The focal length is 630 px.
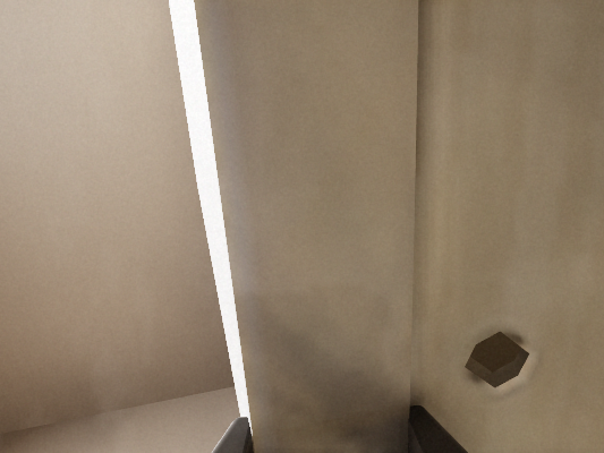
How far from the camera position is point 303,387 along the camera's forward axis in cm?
9.2

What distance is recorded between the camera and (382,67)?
0.07m

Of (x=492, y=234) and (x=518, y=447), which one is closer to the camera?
(x=492, y=234)

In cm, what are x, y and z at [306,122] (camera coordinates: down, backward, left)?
(-1.2, -7.4, -0.1)

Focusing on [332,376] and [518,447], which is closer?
[332,376]

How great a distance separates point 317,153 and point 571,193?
0.134 ft

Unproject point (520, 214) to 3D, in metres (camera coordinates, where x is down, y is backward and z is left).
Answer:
(-0.002, -0.091, -0.032)

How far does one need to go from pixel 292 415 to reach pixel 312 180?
38 millimetres

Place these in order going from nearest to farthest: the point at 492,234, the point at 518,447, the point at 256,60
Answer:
the point at 256,60
the point at 492,234
the point at 518,447

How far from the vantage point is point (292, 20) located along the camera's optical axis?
69 millimetres

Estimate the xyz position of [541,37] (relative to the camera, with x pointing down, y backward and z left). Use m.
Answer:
(-0.024, -0.080, -0.031)

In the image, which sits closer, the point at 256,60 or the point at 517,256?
the point at 256,60

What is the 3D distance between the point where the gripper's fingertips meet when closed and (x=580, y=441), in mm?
48

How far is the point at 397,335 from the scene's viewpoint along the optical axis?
3.56 inches

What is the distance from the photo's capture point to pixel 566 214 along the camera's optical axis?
9.3 centimetres

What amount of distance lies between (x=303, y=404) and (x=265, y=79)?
1.92 inches

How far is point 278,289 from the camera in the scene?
0.08 meters

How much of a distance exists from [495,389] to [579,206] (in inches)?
1.34

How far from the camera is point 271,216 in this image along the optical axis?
0.08 meters

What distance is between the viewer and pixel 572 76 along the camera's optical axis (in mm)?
83

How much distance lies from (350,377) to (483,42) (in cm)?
5.0

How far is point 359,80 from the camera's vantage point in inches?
2.87

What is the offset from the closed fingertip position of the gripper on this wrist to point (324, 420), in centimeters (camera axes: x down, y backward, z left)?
(-0.7, 1.2, 0.1)

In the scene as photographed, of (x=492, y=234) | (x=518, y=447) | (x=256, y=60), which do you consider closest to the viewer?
(x=256, y=60)
